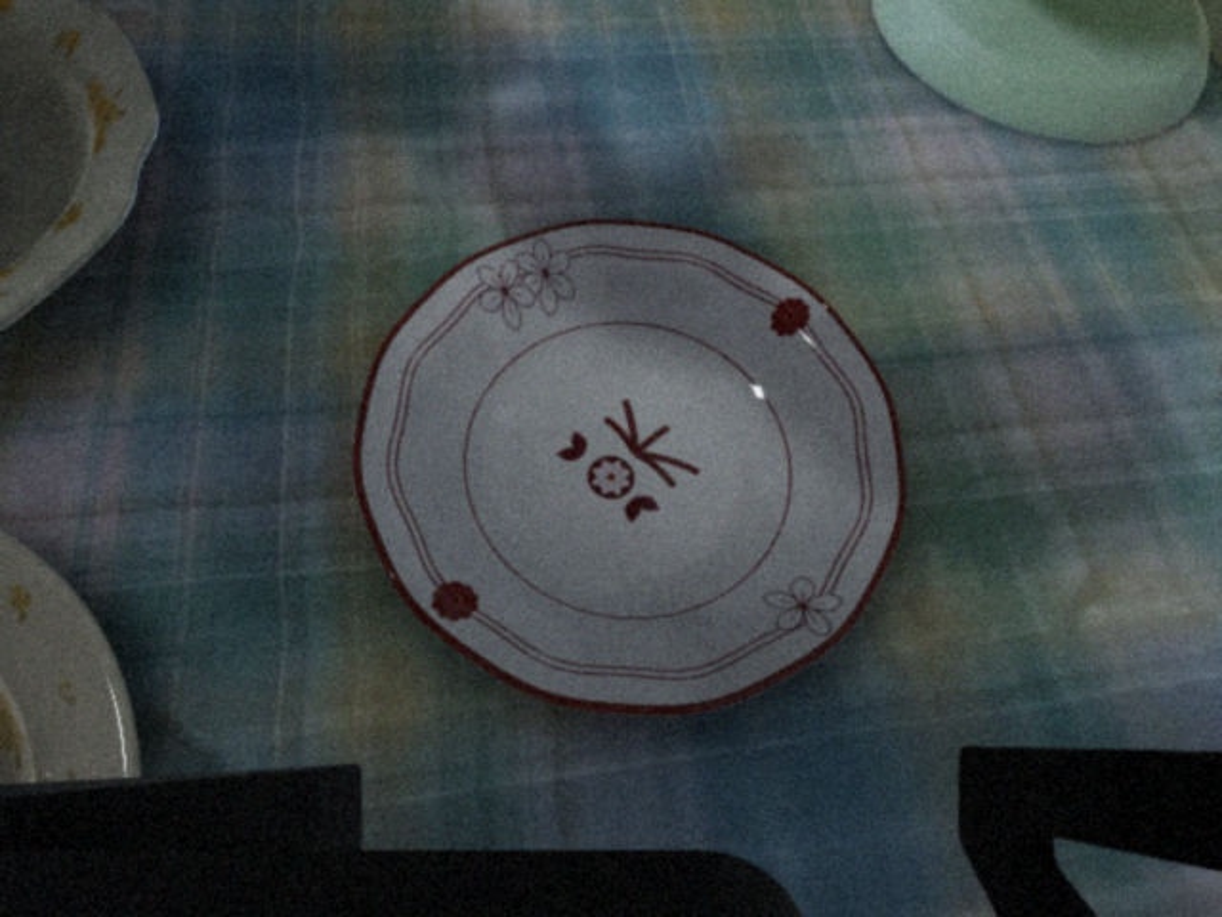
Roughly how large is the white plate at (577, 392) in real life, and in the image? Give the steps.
Real span: about 18.2 cm
Edges: (353, 448), (906, 485)
Span in pixels = sqrt((906 - 353)^2 + (485 - 448)^2) = 554 px
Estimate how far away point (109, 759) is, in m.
0.20
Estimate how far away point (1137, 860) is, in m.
0.24
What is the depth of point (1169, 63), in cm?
38.1
